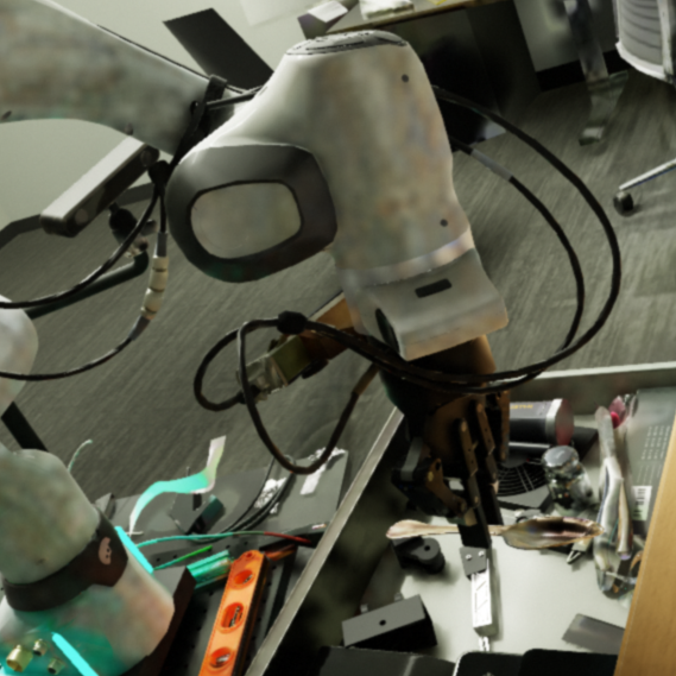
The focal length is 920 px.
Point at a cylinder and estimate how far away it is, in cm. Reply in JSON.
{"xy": [569, 480], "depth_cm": 84.5}
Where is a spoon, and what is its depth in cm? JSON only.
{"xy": [550, 526], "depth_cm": 63.9}
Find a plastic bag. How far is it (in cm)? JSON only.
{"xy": [625, 505], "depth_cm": 78.4}
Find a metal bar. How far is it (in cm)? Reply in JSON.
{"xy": [482, 588], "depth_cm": 82.5}
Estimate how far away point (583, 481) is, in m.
0.848
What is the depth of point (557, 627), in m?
0.770
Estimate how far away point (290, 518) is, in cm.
112.7
